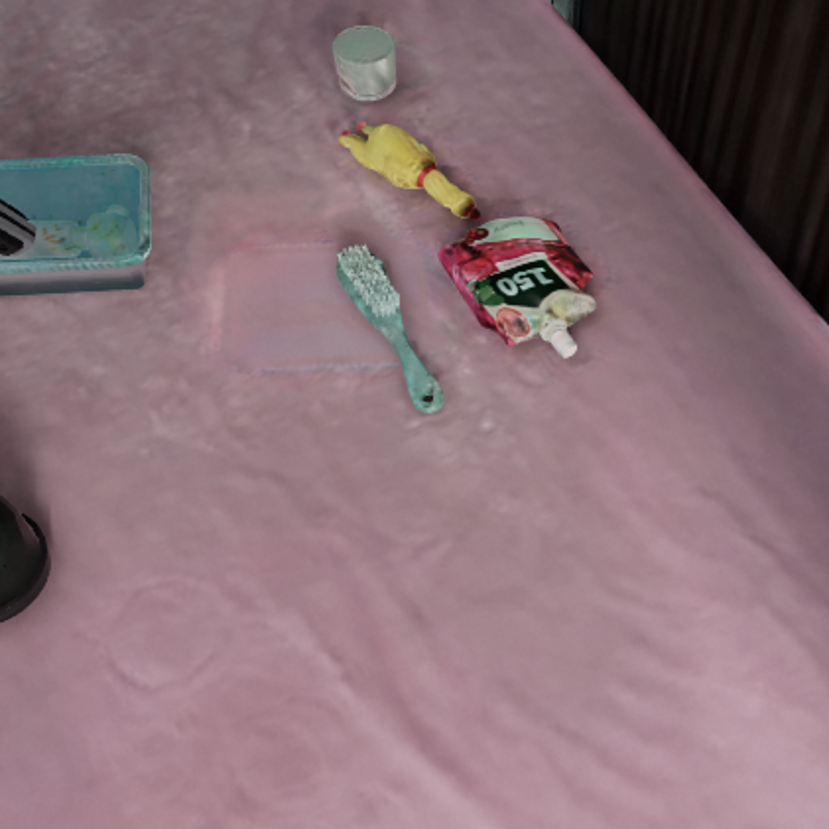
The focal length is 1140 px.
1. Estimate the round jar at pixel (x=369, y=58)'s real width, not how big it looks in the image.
about 5.1cm
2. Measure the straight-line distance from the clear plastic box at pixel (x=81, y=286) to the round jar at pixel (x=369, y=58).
about 31.5cm
